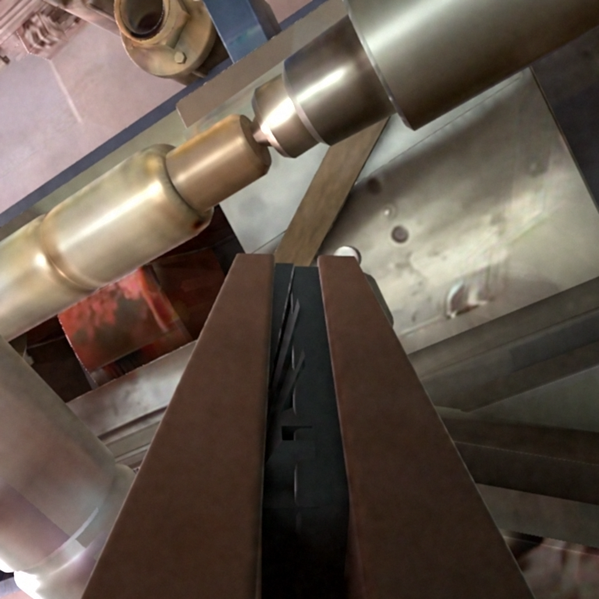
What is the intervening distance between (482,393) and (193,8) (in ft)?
2.057

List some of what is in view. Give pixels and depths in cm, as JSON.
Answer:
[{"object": "metal lathe shaft", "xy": [168, 187], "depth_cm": 19.7}]

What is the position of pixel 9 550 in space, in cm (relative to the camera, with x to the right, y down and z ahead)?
(-3.1, 2.7, 6.0)

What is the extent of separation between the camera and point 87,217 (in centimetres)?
20.5

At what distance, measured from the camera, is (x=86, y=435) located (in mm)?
67

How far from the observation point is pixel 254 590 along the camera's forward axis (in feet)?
0.083

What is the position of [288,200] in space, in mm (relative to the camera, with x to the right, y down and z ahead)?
(-7, -63, 358)

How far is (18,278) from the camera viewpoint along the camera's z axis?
0.219 m

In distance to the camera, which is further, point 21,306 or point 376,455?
point 21,306

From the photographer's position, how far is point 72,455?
0.208 ft

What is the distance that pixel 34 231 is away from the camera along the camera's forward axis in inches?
8.58

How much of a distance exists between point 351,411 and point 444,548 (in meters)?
0.011

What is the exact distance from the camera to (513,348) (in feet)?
0.873

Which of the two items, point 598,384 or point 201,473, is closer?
point 201,473

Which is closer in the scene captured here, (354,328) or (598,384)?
(354,328)

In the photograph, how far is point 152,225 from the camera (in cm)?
20.2

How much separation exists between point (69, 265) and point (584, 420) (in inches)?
8.25

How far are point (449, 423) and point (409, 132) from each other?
17.9cm
